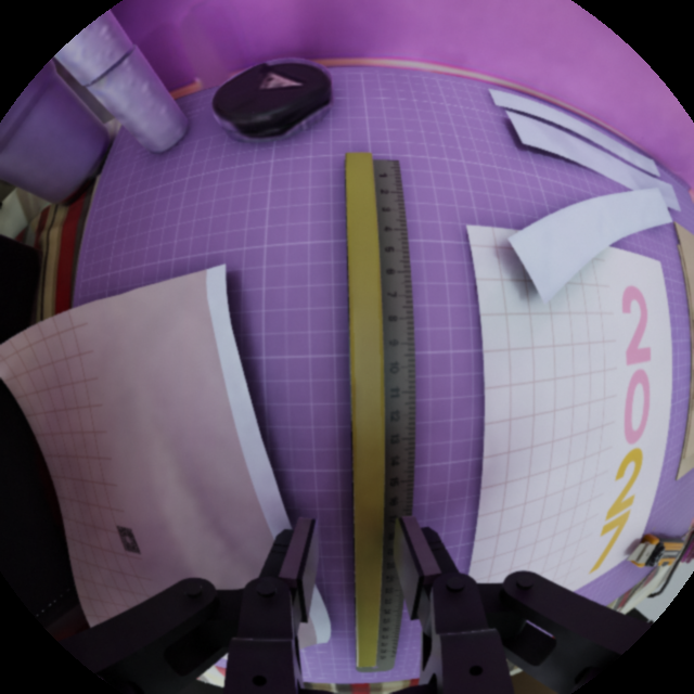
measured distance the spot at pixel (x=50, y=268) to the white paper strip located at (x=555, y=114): 0.393 m
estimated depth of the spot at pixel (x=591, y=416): 0.112 m
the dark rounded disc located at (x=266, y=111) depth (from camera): 0.101 m
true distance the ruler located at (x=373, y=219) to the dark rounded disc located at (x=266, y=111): 0.080 m
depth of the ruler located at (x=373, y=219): 0.108 m
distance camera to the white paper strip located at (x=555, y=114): 0.117 m
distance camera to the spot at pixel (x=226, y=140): 0.122 m
